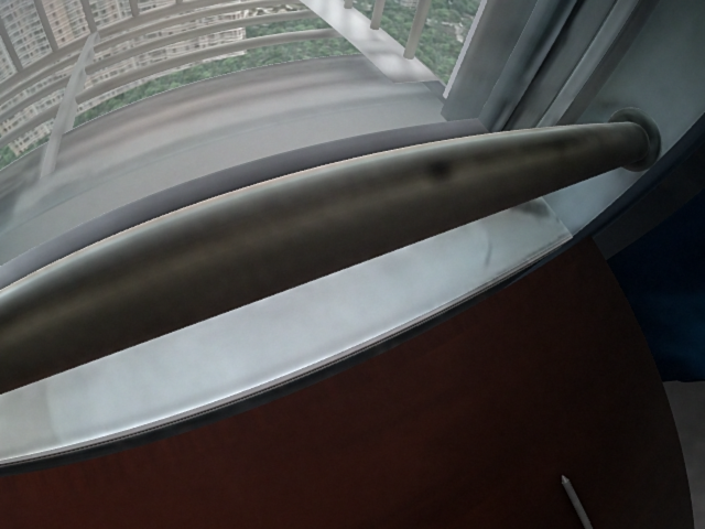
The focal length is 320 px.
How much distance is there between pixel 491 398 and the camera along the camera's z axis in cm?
21.9

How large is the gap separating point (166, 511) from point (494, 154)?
0.934ft

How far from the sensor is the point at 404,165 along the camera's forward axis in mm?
98

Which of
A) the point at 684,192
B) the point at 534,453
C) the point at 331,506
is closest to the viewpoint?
the point at 331,506

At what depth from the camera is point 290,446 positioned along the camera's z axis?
188 millimetres

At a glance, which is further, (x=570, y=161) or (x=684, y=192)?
(x=684, y=192)

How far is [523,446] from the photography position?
0.203 metres

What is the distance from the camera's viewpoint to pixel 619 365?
24.4 centimetres

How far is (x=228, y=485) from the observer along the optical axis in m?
0.169

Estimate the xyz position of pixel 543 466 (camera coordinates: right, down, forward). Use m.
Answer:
(0.158, 0.167, 0.196)

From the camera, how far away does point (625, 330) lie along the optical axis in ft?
0.863

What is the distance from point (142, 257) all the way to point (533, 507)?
0.305m

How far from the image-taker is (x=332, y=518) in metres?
0.169

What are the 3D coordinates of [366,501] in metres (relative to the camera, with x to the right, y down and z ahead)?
(0.009, 0.161, 0.177)

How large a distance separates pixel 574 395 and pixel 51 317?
1.133ft

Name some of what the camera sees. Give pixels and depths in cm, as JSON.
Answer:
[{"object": "long rounded rod", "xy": [294, 225], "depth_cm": 8.5}]

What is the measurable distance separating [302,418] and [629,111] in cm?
36.7

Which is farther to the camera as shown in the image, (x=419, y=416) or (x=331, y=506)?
(x=419, y=416)
